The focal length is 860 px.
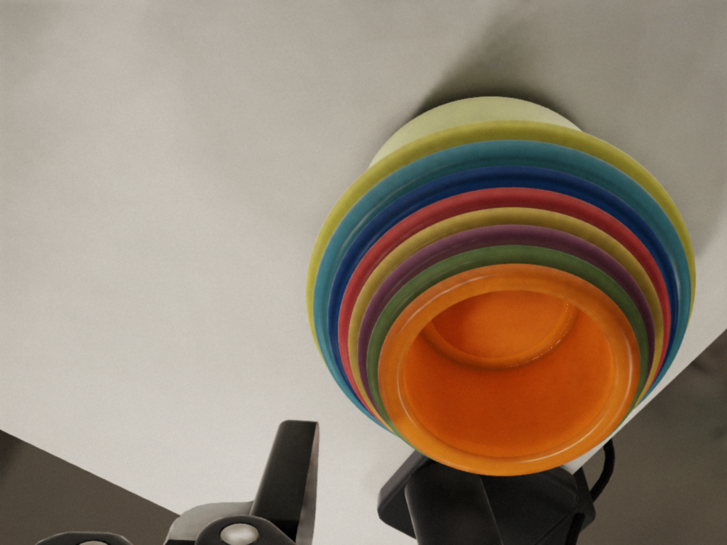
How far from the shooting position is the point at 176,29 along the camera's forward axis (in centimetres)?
21.1

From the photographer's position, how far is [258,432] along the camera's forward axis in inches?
10.79

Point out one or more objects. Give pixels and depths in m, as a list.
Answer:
- orange stacking cup (469, 345): 0.198 m

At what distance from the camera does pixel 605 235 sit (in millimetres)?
163

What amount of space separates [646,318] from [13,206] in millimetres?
169

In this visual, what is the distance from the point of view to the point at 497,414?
0.189m

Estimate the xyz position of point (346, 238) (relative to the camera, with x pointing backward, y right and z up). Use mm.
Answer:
(-179, -3, 7)

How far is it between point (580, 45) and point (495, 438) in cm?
9.7

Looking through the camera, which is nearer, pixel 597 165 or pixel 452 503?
pixel 597 165

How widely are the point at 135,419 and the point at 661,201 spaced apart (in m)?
0.176

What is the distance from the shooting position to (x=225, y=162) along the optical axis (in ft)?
0.747

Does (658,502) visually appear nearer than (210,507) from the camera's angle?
No

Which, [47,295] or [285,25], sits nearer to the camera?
[285,25]

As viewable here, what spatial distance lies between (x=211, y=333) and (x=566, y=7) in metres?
0.134

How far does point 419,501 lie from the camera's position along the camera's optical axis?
25.6 centimetres

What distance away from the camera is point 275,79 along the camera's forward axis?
216 millimetres

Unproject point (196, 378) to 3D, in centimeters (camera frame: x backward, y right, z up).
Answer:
(-26.4, -5.1, -3.3)

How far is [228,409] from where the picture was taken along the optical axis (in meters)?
0.270
